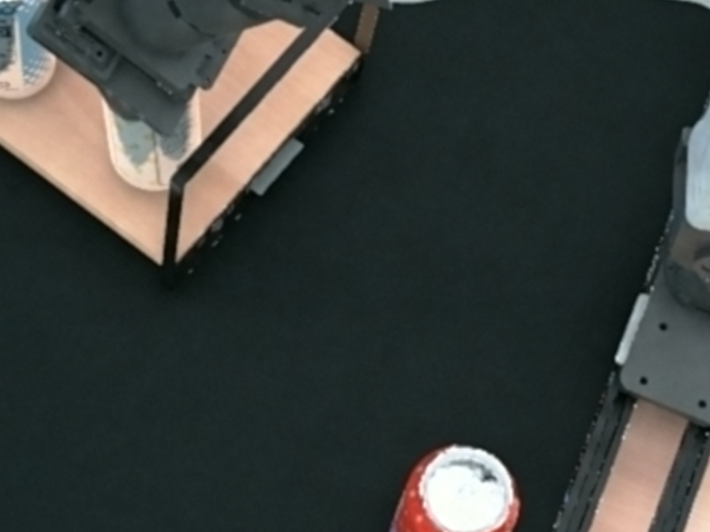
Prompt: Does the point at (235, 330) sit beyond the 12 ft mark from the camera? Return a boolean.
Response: false

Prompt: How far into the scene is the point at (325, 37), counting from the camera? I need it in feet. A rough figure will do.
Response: 5

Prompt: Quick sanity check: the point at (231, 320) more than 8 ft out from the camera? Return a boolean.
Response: false

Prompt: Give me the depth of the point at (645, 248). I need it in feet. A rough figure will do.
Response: 5

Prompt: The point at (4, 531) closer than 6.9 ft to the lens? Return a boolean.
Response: true

